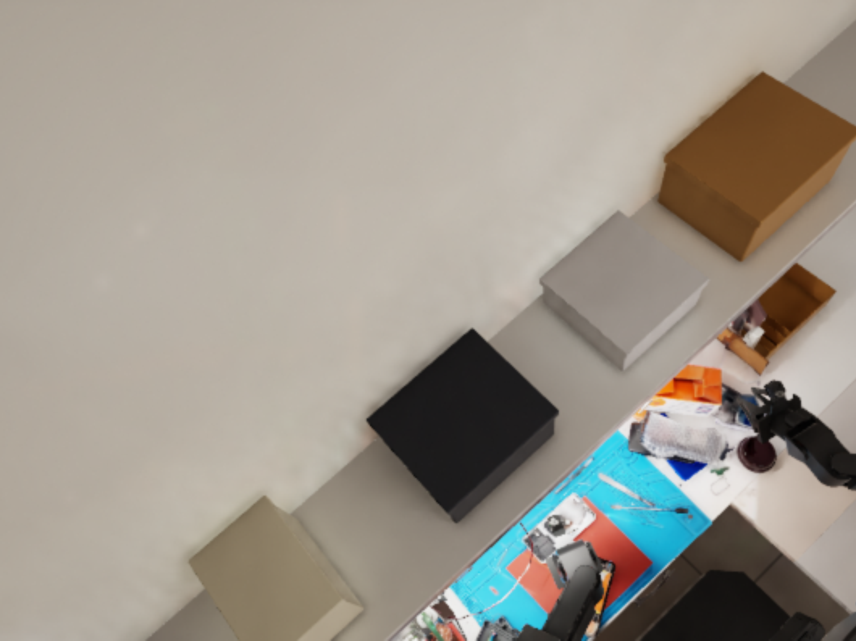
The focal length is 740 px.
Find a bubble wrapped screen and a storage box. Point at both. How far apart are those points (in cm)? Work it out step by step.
Bubble wrapped screen: pixel (698, 449), depth: about 168.8 cm
Storage box: pixel (780, 162), depth: about 132.2 cm
Offset across the image: about 57.6 cm
Depth offset = 168.8 - 132.2 = 36.6 cm
Distance = sqrt(offset across the image^2 + depth offset^2) = sqrt(57.6^2 + 36.6^2) = 68.2 cm
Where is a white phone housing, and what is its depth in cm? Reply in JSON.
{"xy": [585, 514], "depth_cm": 169.7}
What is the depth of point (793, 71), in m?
1.573
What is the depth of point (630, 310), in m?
1.310
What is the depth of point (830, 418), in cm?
170.5
